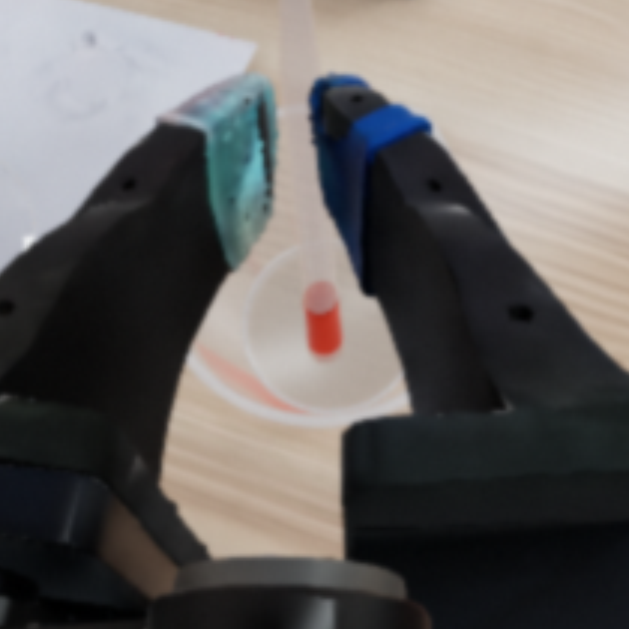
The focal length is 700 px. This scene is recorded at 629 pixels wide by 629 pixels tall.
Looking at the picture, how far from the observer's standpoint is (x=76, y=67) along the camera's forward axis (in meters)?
0.275

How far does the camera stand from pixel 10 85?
0.275m

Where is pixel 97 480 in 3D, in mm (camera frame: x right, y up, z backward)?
(-15, -12, -46)

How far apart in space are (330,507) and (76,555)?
200mm

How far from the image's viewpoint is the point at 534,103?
10.39 inches

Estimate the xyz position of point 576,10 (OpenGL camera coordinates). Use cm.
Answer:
(11.5, 13.2, -27.2)

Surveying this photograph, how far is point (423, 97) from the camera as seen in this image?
266mm

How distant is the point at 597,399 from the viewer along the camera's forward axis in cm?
4.7

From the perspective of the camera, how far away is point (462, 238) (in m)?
0.067

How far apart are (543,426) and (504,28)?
268 mm

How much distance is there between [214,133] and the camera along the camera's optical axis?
89 millimetres

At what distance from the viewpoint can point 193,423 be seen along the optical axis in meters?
0.245

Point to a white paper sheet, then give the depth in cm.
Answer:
(55, 100), 27.2 cm

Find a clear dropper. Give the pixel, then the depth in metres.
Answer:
(315, 292), 0.168 metres
